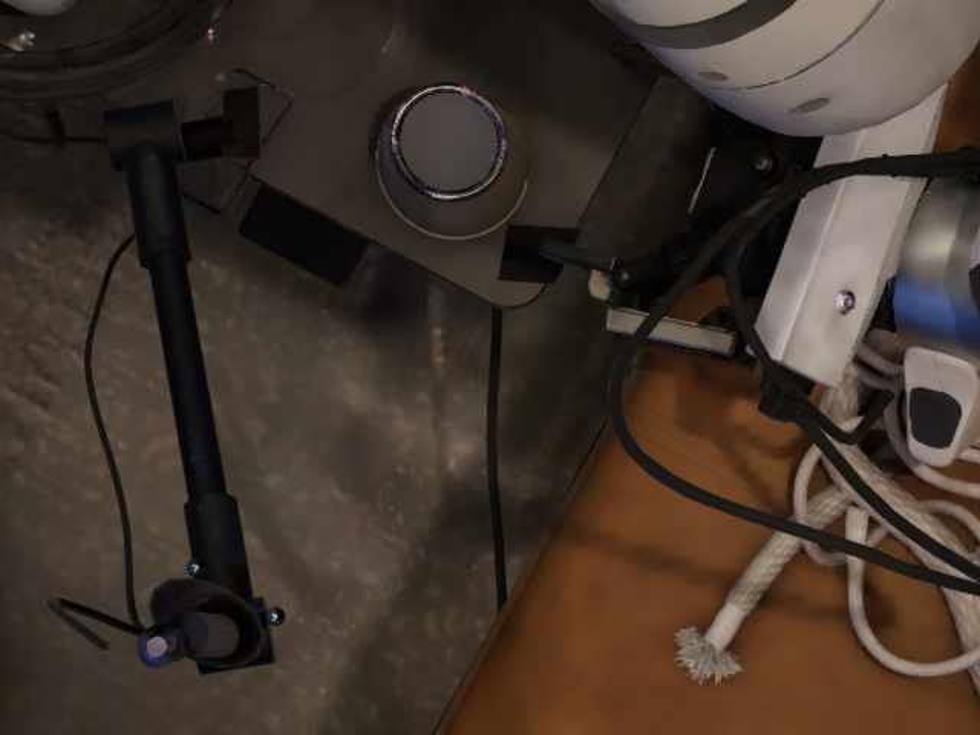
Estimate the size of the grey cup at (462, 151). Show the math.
Physical size ≈ 7.1 cm
Edges: (399, 215), (506, 108)
Apparent size = √((506 - 399)² + (215 - 108)²) = 151 px
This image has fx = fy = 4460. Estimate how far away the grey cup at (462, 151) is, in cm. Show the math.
Distance = focal length · physical size / apparent size = 4460 · 7.1 / 151 = 209.7 cm
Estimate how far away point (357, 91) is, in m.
2.03
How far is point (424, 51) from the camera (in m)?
2.03
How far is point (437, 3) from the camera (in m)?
2.03
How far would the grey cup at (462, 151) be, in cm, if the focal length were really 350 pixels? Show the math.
Distance = focal length · physical size / apparent size = 350 · 7.1 / 151 = 16.5 cm
